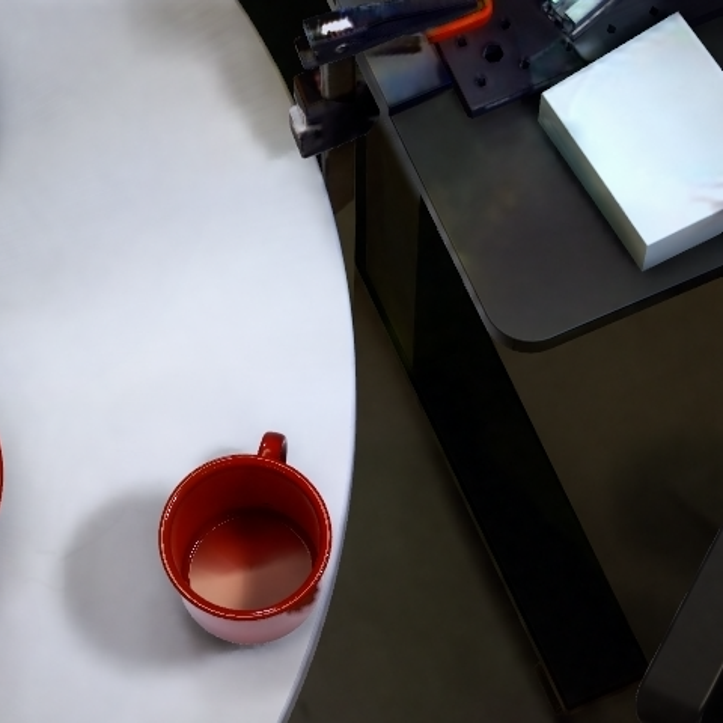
Can the hand, opened 0.2 m, get around the red mug at column 259, row 536? True or false?
true

